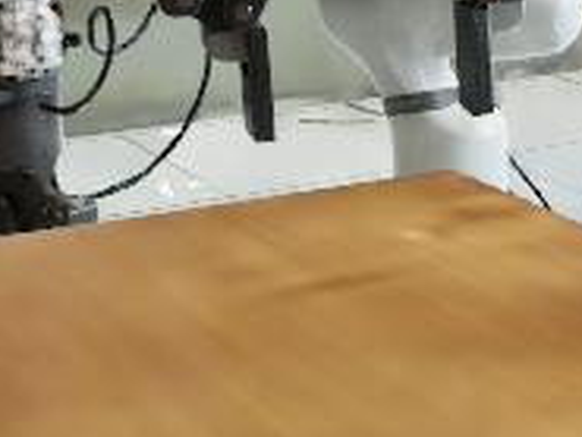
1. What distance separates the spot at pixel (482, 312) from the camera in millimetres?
292
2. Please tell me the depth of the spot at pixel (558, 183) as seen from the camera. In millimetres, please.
2205
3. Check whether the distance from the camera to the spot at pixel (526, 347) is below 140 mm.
No.
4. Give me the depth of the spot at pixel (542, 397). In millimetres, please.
254
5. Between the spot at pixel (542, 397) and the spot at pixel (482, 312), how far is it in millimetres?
39
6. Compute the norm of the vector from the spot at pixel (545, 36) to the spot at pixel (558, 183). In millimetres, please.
747
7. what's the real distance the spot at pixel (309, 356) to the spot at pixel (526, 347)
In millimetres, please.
36
